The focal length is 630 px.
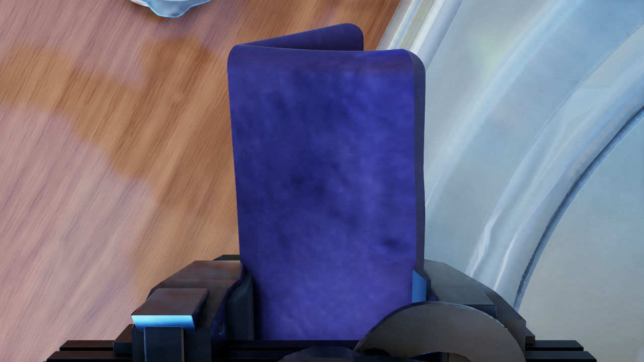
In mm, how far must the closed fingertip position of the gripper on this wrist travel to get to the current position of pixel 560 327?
111

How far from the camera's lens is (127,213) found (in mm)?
272

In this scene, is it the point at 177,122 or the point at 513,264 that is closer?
the point at 513,264

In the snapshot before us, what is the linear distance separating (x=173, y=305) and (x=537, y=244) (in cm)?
14.8

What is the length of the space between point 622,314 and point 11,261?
0.24 m

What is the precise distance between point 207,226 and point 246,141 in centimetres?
15.9

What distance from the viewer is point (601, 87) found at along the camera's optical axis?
209 mm

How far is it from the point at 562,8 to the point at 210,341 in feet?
0.52

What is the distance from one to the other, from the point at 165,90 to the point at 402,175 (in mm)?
168

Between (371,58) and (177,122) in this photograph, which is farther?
(177,122)

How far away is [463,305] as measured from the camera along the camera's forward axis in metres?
0.10

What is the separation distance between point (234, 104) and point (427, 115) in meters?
0.12

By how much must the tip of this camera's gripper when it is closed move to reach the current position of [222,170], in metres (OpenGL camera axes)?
(-0.046, 0.035, -0.123)

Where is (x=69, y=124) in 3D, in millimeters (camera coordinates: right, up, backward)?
(-103, 23, -257)

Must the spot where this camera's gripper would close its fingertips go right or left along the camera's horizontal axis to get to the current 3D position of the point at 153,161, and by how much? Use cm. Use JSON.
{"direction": "left", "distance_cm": 7.5}

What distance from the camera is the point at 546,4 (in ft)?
0.68

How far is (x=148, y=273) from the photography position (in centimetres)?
28.0

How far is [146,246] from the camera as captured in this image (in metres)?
0.28

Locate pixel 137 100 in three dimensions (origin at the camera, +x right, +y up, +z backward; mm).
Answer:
(-78, 34, -264)

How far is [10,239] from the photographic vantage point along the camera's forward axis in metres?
0.26

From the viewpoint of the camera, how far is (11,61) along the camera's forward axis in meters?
0.24

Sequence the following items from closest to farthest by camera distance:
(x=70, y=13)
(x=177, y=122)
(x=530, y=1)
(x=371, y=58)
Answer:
(x=371, y=58), (x=530, y=1), (x=70, y=13), (x=177, y=122)

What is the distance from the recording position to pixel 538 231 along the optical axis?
0.714 ft

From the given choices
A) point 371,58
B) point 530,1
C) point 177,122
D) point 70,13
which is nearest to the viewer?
point 371,58

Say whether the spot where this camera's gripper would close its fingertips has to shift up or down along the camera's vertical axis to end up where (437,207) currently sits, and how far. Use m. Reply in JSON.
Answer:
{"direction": "up", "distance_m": 0.021}

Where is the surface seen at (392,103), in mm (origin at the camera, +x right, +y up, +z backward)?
(14, 15, -123)
